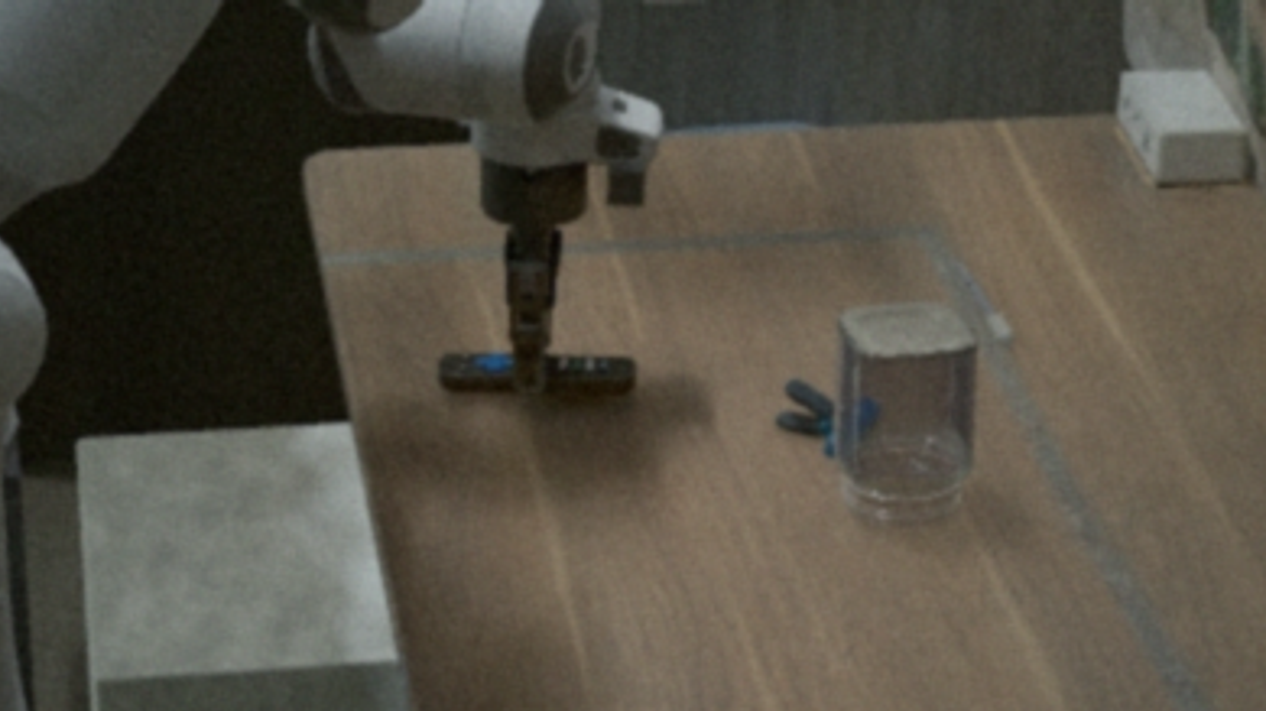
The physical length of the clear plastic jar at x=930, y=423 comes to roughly 0.5 ft.
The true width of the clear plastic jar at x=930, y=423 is 0.3 ft.
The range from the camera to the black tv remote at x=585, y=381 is 10.6 ft.
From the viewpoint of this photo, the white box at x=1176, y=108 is 11.9 ft away.
